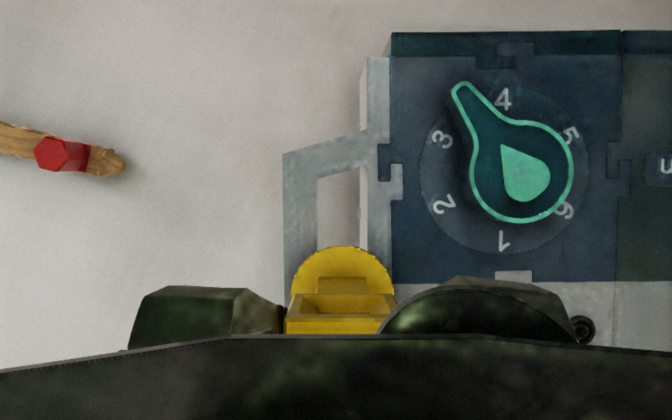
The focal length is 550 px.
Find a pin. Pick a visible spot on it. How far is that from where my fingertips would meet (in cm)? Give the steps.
Where the fingertips would meet: pixel (343, 324), depth ≈ 19.0 cm
Pin: pixel (46, 152), depth ≈ 28.3 cm
Forward = object depth − fingertip depth = 28.3 − 19.0 = 9.3 cm
Right of the fingertips ≈ -15.1 cm
Down from the fingertips ≈ -6.9 cm
Total distance = √(forward² + right² + down²) = √(9.3² + (-15.1)² + (-6.9)²) = 19.0 cm
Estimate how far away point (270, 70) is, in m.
0.327
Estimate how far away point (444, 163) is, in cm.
24.3
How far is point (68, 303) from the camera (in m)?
0.336
